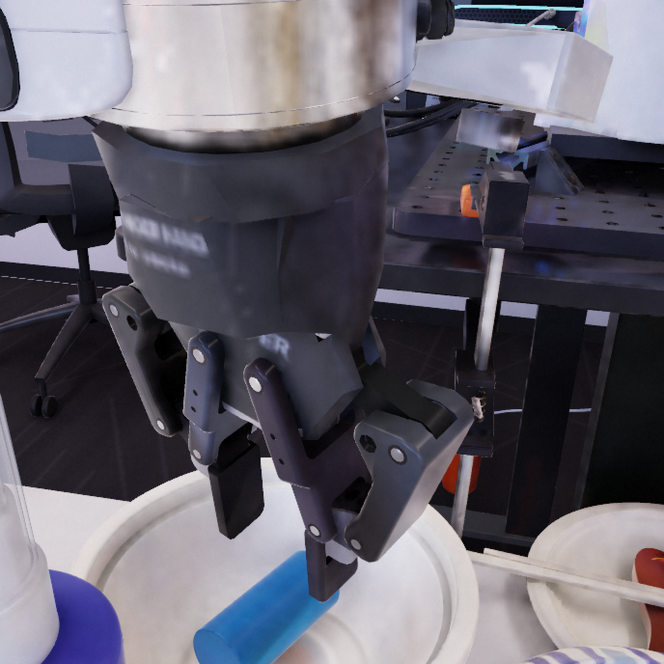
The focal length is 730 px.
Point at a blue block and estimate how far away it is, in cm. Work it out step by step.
Pixel: (233, 645)
Opposite edges: (240, 595), (287, 648)
Size in pixels = sqrt((287 - 240)**2 + (648 - 595)**2) = 71 px
True size ~ 2.9 cm
Depth = focal length * true size / size in pixels = 730 * 2.9 / 71 = 29.8 cm
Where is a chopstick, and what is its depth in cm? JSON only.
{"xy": [475, 557], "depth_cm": 34.5}
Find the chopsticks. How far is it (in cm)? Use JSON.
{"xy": [572, 570], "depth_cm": 33.8}
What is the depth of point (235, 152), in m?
0.163
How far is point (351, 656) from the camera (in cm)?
30.9
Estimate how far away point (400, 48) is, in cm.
16.0
